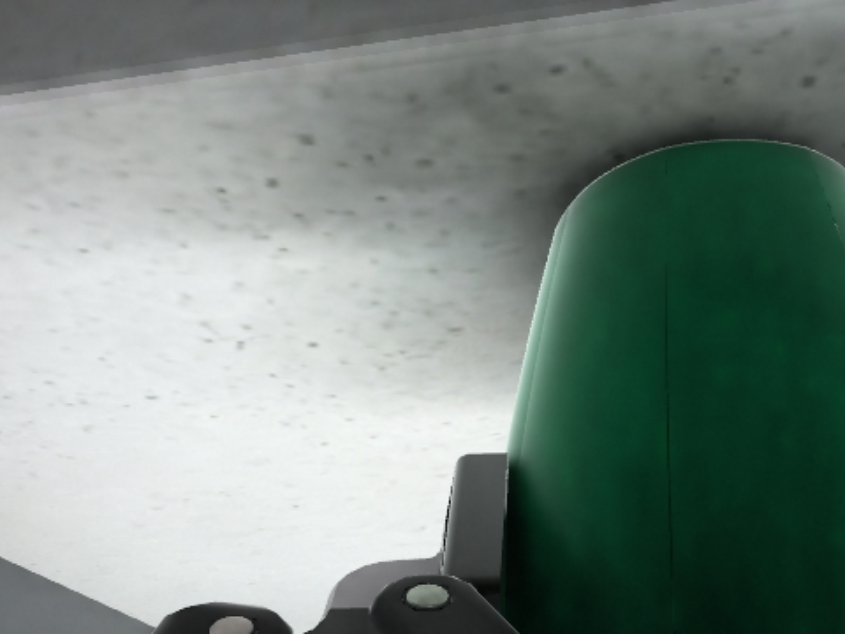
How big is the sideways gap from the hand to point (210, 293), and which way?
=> 3.3 in to the left, roughly.
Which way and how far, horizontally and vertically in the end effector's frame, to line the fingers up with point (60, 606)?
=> Shift 9.1 in to the left and 7.9 in down.
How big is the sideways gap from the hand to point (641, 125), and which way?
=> 0.5 in to the left, roughly.
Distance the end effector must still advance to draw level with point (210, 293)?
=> 1.7 in ahead.
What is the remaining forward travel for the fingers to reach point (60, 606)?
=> 11.9 in forward.
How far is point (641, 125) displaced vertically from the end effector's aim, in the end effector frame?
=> I'd say 2.0 in up.
